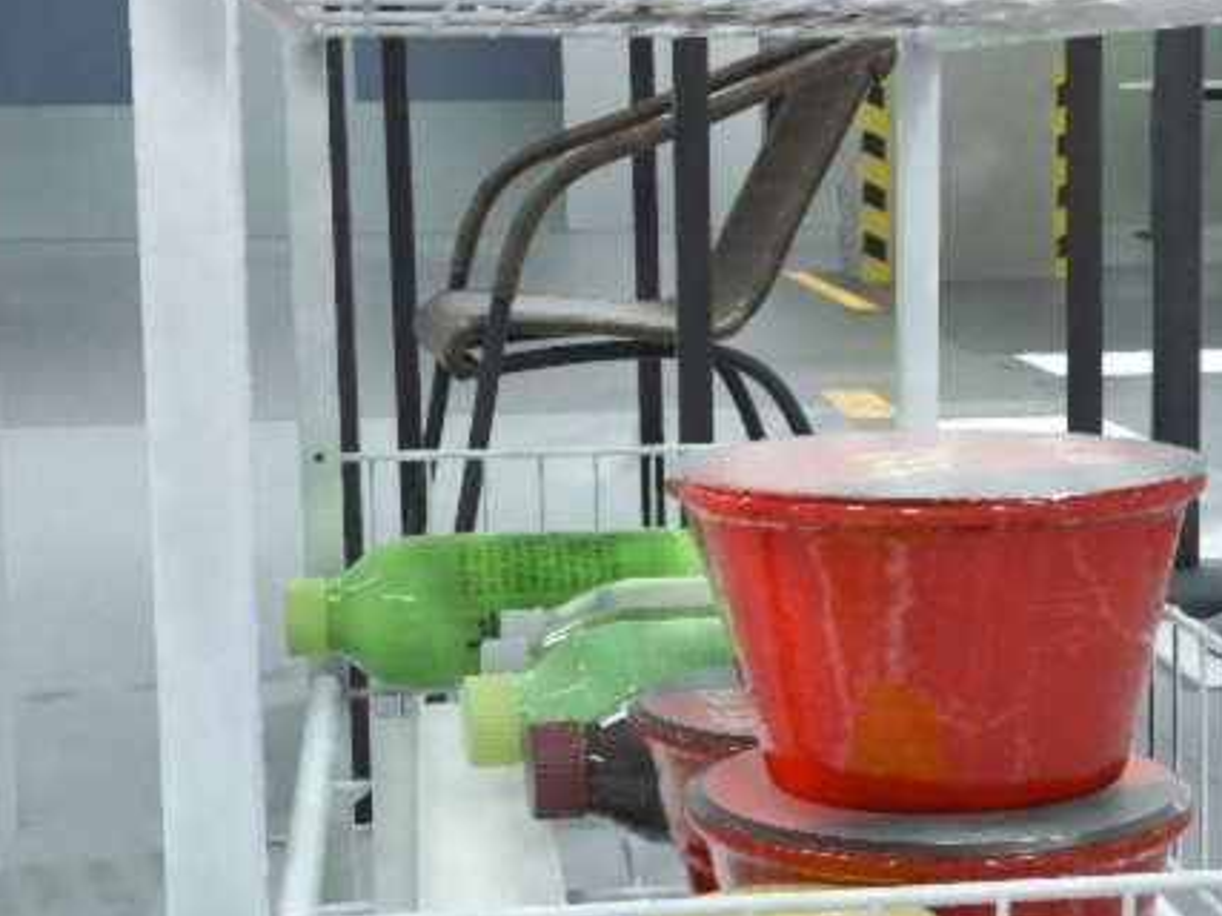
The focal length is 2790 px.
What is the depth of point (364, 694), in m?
1.144
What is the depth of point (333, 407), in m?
1.134
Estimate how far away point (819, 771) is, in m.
0.629
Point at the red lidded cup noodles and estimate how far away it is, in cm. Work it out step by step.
Position in the image: (914, 659)
Opposite edges: (727, 622), (1158, 622)
Span in pixels = 1158 - 727 = 431 px
Physical span ≈ 9.8 cm
Distance from the camera = focal length * physical span / span in pixels = 2790 * 9.8 / 431 = 63.4 cm
